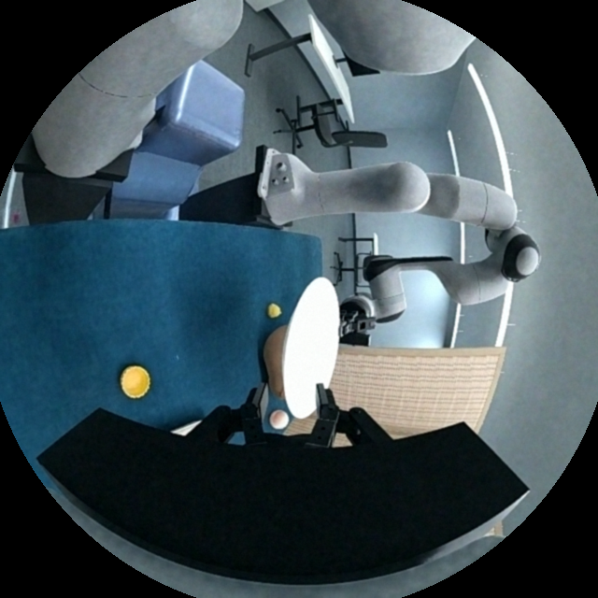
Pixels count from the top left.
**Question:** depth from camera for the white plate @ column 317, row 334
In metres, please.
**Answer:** 0.337

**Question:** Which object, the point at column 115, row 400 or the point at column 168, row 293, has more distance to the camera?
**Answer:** point at column 168, row 293

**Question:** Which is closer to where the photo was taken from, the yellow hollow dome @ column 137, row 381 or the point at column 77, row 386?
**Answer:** point at column 77, row 386

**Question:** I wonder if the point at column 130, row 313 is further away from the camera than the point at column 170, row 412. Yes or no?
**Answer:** No

